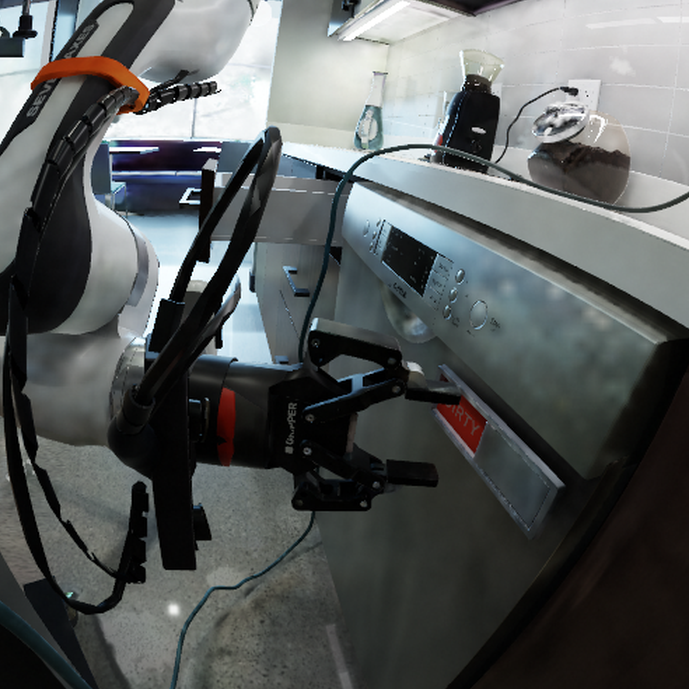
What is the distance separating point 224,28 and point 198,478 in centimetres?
110.7

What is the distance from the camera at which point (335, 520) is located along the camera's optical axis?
79.0 cm

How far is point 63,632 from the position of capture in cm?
58.3

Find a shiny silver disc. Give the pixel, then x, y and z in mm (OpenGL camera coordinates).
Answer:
(562, 125), at (415, 419, -713)

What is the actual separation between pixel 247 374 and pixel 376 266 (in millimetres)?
308

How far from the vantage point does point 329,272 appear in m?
0.881

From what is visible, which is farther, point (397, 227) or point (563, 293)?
point (397, 227)

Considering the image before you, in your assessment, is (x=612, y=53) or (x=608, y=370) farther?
(x=612, y=53)

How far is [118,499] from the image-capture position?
1016mm

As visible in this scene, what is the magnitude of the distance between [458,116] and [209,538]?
3.782 feet

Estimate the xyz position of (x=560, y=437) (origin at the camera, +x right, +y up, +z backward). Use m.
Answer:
(0.135, -0.057, -0.252)

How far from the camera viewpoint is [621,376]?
215mm

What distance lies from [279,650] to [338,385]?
736mm

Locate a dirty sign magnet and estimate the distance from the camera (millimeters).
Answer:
(465, 429), 359 millimeters

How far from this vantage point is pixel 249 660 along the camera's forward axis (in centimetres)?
70.3

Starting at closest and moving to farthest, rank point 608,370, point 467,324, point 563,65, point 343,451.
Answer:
point 608,370 < point 343,451 < point 467,324 < point 563,65

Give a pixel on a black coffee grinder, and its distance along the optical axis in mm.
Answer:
(478, 107), 1045 mm

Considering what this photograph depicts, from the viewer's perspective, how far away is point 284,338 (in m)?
1.418

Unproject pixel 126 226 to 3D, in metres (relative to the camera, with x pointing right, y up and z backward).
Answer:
(-0.152, 0.084, -0.281)

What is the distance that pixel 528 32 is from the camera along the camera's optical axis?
1.041 metres
